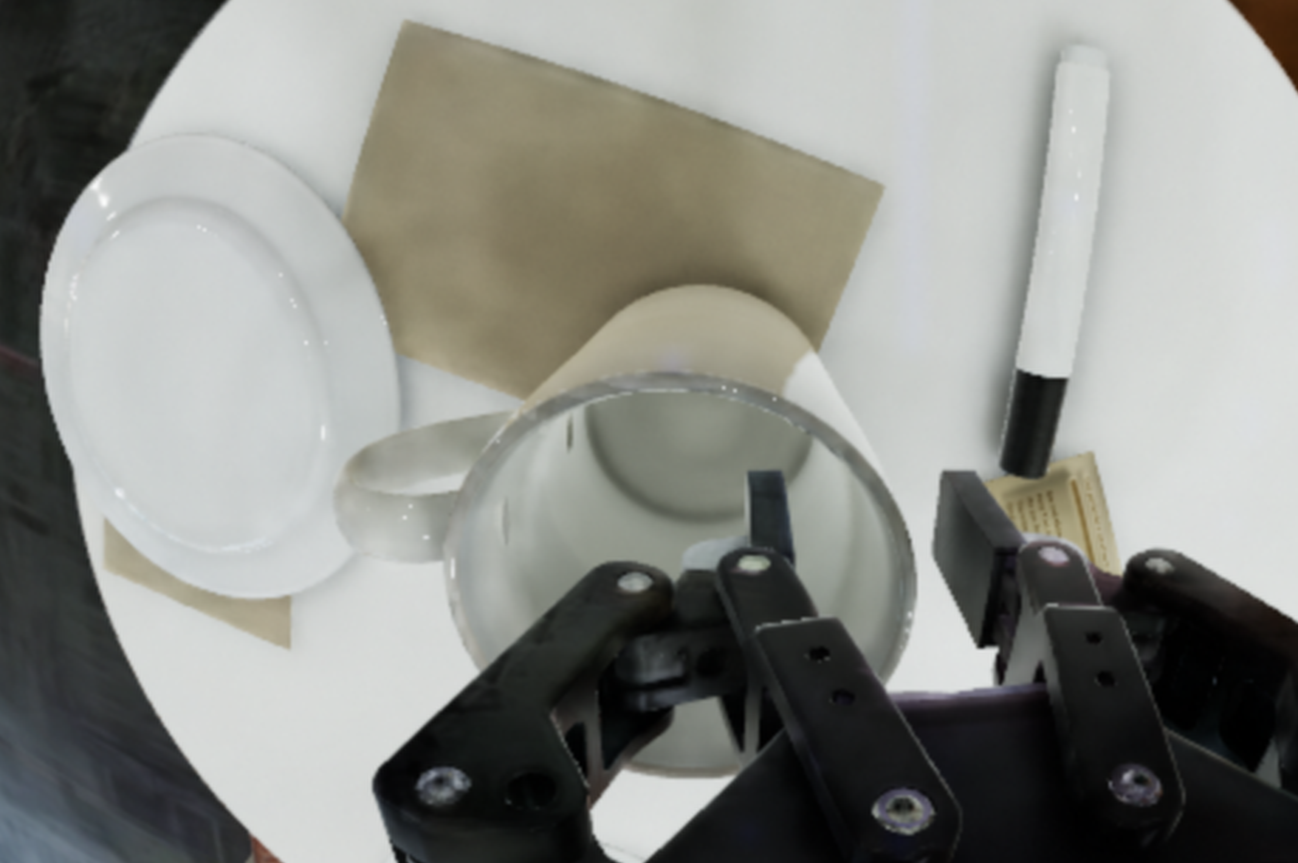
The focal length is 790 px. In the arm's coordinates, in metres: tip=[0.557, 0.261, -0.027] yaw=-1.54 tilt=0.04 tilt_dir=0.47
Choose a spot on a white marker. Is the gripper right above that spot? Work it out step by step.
White marker: at (1065, 255)
Going straight down, the gripper lands at: (829, 431)
Gap right in the image: about 0.077 m
Gap up in the image: about 0.050 m
Image right, in the arm's axes = (cos(yaw), sin(yaw)) = (cos(-1.54), sin(-1.54)) = (0.031, -1.000)
Image up, in the arm's axes = (-sin(yaw), cos(yaw)) = (1.000, 0.031)
Move = gap right * image right + gap up * image up = 0.077 * (0.031, -1.000) + 0.050 * (1.000, 0.031) = (0.052, -0.075) m
Target = tip + move = (0.557, 0.261) + (0.052, -0.075) = (0.609, 0.186) m
Length of the move = sqrt(0.052^2 + (-0.075)^2) = 0.091 m
Lined up (within 0.02 m)? 0.091 >= 0.02, so no
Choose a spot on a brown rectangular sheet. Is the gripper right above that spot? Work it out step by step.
Brown rectangular sheet: at (492, 283)
Going straight down, the gripper lands at: (829, 431)
Gap right in the image: about -0.106 m
Gap up in the image: about 0.035 m
Image right, in the arm's axes = (cos(yaw), sin(yaw)) = (cos(-1.54), sin(-1.54)) = (0.031, -1.000)
Image up, in the arm's axes = (-sin(yaw), cos(yaw)) = (1.000, 0.031)
Move = gap right * image right + gap up * image up = -0.106 * (0.031, -1.000) + 0.035 * (1.000, 0.031) = (0.032, 0.107) m
Target = tip + move = (0.557, 0.261) + (0.032, 0.107) = (0.589, 0.368) m
Length of the move = sqrt(0.032^2 + 0.107^2) = 0.112 m
Lined up (within 0.02 m)? 0.112 >= 0.02, so no
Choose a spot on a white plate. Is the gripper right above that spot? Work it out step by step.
White plate: at (238, 328)
Going straight down, the gripper lands at: (829, 431)
Gap right in the image: about -0.201 m
Gap up in the image: about 0.023 m
Image right, in the arm's axes = (cos(yaw), sin(yaw)) = (cos(-1.54), sin(-1.54)) = (0.031, -1.000)
Image up, in the arm's axes = (-sin(yaw), cos(yaw)) = (1.000, 0.031)
Move = gap right * image right + gap up * image up = -0.201 * (0.031, -1.000) + 0.023 * (1.000, 0.031) = (0.017, 0.202) m
Target = tip + move = (0.557, 0.261) + (0.017, 0.202) = (0.574, 0.463) m
Length of the move = sqrt(0.017^2 + 0.202^2) = 0.203 m
Lined up (within 0.02 m)? 0.203 >= 0.02, so no
